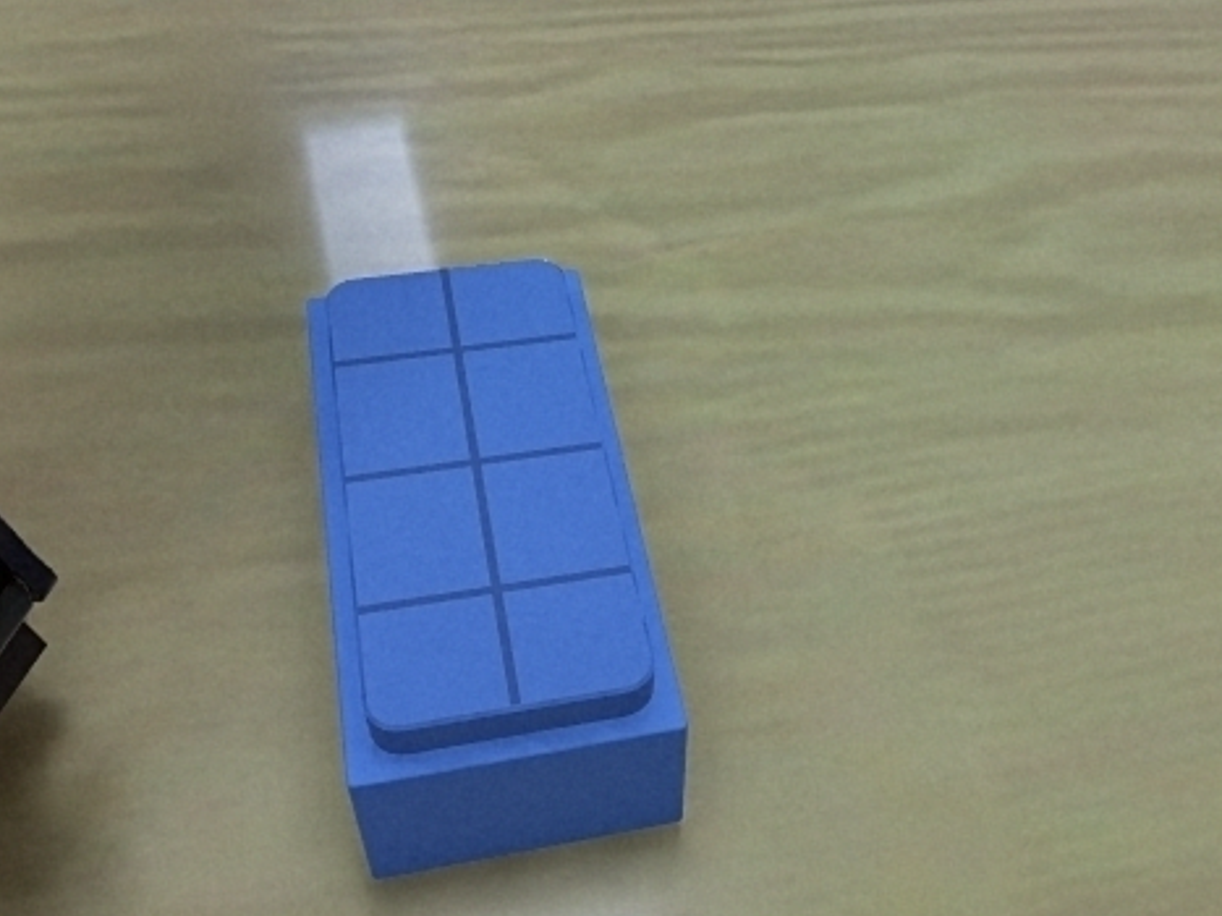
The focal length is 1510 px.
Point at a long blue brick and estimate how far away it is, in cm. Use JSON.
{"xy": [556, 616], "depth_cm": 14.3}
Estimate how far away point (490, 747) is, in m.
0.14
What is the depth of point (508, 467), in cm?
15.4
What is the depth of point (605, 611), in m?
0.14
